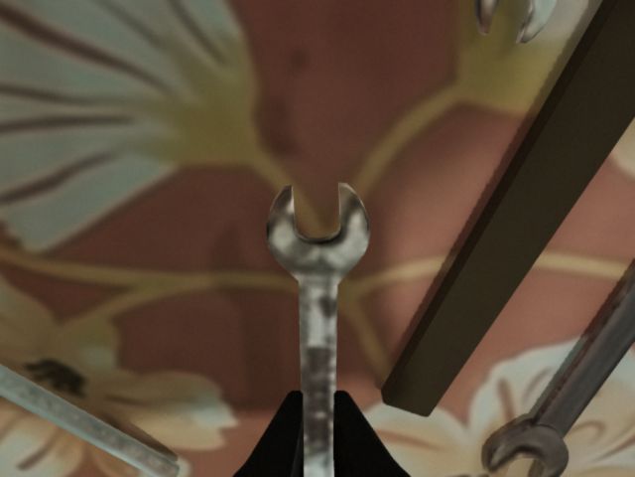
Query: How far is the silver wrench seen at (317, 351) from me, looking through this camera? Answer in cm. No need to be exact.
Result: Its depth is about 10 cm.
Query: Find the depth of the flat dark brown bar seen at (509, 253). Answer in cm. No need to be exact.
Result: 10 cm.
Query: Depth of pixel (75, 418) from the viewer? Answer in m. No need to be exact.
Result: Pixel (75, 418) sits about 0.11 m away.
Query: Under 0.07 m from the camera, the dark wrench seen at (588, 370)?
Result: No
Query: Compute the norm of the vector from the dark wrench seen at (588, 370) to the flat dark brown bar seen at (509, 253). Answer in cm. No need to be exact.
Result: It's about 4 cm.
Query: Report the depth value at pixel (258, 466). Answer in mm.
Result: Maybe 75 mm.
